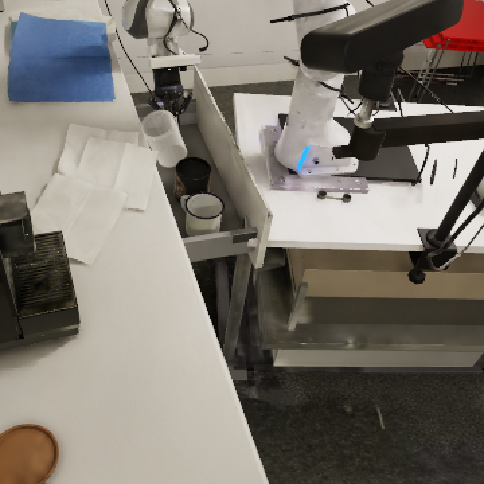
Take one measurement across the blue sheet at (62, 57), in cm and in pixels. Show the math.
Real span ≈ 25.4 cm
Endpoints: (9, 57), (110, 57)
Apparent span = 110 − 9 = 101 px
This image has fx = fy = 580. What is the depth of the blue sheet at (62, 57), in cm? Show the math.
Distance = focal length × real span ÷ apparent span = 580 × 25.4 ÷ 101 = 145.9 cm
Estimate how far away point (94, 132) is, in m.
1.29
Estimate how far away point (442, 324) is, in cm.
175.4
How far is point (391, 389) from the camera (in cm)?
194.9
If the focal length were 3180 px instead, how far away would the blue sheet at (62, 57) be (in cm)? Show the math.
Distance = focal length × real span ÷ apparent span = 3180 × 25.4 ÷ 101 = 799.7 cm
